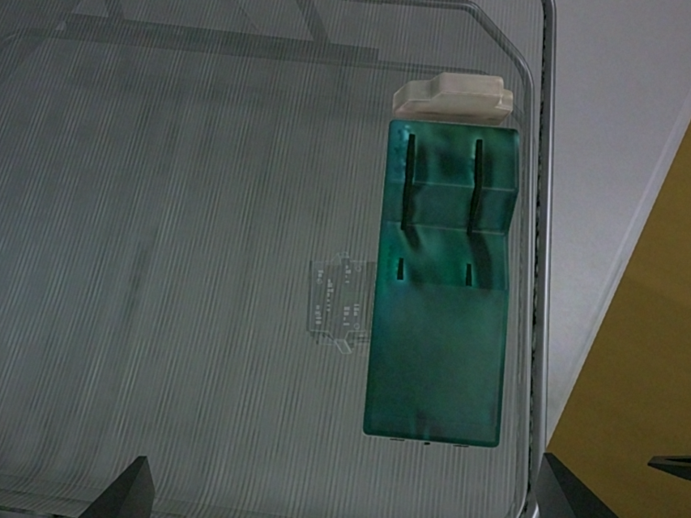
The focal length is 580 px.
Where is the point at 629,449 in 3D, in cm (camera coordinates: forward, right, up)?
(102.3, 50.2, -33.7)

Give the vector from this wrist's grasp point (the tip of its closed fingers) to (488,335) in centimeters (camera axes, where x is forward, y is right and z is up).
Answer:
(8.0, 4.5, 1.5)

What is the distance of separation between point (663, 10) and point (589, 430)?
0.786 m

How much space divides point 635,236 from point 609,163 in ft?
0.183

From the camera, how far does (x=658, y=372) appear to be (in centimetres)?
107.0

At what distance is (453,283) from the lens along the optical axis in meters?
0.185

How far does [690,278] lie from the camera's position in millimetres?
1133

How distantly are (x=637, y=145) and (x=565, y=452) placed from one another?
29.92 inches

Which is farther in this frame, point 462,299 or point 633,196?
point 633,196

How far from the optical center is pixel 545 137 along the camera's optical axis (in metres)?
0.240

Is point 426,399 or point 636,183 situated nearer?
point 426,399

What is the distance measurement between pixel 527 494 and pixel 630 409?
985mm

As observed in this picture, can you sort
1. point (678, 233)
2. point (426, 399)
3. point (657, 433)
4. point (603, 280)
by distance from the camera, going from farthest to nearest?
point (678, 233) → point (657, 433) → point (603, 280) → point (426, 399)

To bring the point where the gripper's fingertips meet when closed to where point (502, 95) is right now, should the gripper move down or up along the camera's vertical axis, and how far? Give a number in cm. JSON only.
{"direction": "up", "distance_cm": 9.3}

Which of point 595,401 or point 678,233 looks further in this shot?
point 678,233

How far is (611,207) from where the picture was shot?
39.9 centimetres

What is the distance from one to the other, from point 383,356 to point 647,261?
112.8cm

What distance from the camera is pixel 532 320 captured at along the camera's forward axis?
216 mm

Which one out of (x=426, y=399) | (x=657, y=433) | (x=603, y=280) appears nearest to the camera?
(x=426, y=399)

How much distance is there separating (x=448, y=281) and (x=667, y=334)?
108.5 cm

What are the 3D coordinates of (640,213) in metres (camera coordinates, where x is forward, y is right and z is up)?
(0.399, 0.203, 0.031)

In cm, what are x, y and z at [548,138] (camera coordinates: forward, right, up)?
(23.9, 8.4, 5.0)

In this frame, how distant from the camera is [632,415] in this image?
1.044m

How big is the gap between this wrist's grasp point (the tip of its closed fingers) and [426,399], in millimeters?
83

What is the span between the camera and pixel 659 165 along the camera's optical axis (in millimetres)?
411

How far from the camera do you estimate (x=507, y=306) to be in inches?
7.24
